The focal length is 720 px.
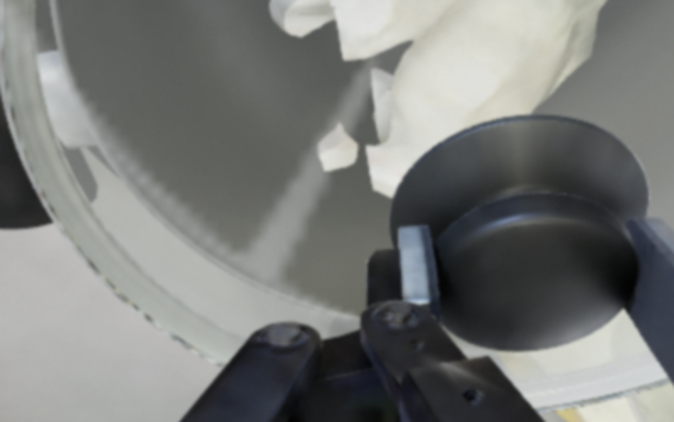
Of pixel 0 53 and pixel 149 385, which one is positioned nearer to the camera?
pixel 0 53

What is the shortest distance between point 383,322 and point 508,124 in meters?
0.06

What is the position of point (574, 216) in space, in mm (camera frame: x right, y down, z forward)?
(46, 1, 140)

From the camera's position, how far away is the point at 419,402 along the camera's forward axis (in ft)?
0.30

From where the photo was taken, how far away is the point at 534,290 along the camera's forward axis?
0.15 meters

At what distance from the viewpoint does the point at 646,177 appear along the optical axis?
0.523 feet

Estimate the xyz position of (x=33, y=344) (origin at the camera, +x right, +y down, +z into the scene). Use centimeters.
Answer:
(-20.6, 9.1, 49.5)

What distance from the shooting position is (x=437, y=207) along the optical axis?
16.0cm

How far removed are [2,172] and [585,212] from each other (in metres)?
0.18

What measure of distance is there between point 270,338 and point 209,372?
419 mm

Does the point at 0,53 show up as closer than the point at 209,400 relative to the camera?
No

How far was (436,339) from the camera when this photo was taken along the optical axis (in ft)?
0.37

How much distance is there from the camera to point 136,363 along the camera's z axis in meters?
0.51

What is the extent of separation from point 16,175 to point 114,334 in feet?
0.88

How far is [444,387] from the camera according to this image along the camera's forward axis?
3.64 inches

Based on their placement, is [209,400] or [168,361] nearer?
[209,400]

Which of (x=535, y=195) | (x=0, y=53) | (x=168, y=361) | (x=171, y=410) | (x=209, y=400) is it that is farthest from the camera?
(x=171, y=410)

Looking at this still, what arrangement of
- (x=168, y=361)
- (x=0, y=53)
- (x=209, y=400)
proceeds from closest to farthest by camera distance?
(x=209, y=400)
(x=0, y=53)
(x=168, y=361)

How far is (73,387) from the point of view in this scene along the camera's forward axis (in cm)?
53.0

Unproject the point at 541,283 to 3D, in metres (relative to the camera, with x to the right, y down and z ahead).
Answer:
(0.041, 0.015, 0.145)

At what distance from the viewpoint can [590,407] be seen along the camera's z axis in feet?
1.70
